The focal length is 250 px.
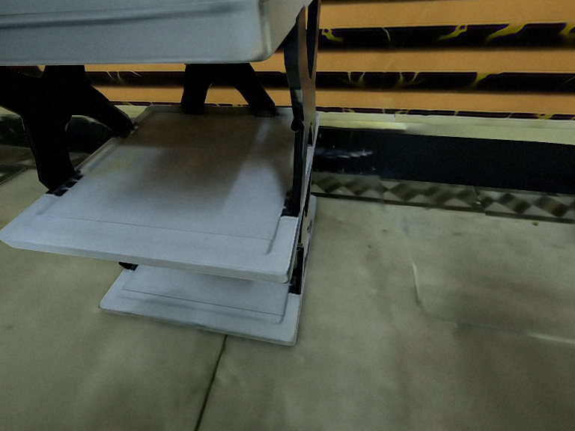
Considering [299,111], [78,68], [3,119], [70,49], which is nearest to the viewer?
[70,49]

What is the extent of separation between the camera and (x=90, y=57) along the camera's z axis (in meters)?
0.09

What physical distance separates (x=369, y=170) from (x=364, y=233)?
15.2 centimetres

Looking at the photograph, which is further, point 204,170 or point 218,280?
point 218,280

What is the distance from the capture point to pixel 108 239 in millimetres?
209

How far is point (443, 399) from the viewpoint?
253mm

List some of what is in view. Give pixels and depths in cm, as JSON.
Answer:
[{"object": "white rectangular stand", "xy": [164, 188], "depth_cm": 25.5}]

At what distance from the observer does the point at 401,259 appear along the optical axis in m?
0.37

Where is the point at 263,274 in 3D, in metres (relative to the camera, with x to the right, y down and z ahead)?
(-0.018, 0.044, 0.183)

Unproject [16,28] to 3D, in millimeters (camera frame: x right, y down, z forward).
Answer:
(-92, -63, 84)

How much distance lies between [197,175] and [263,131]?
0.11 metres

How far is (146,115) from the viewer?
1.200 feet

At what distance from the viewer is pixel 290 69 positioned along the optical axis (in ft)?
0.43

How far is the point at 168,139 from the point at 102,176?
0.09 m

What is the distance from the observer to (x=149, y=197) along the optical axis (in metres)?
0.25

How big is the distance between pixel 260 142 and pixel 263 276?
0.18 m

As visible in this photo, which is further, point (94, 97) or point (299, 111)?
point (94, 97)

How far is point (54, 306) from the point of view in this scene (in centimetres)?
34.8
